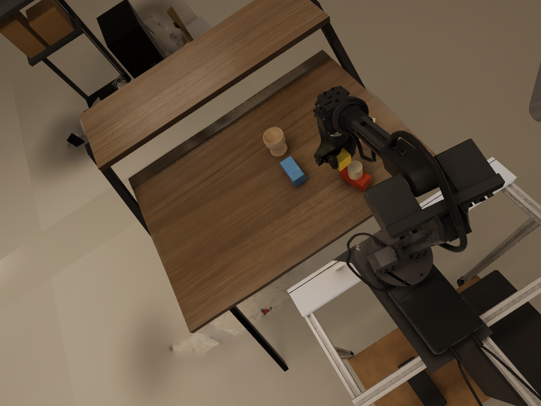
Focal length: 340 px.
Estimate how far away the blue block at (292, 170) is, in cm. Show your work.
Real size: about 6.7 cm
Opposite edges: (284, 159), (301, 183)
Size in the image = sqrt((301 - 284)^2 + (183 - 159)^2) = 29 px
Distance = focal length * real size / size in the image = 340 * 6.7 / 29 = 78.6 cm
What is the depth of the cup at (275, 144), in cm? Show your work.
Real size: about 7.1 cm
Opposite edges: (270, 128), (280, 156)
Size in the image = sqrt((280 - 270)^2 + (156 - 128)^2) = 30 px
Distance = focal length * real size / size in the image = 340 * 7.1 / 30 = 80.5 cm
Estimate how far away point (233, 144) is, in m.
0.862
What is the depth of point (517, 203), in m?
0.671
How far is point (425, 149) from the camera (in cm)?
27.0
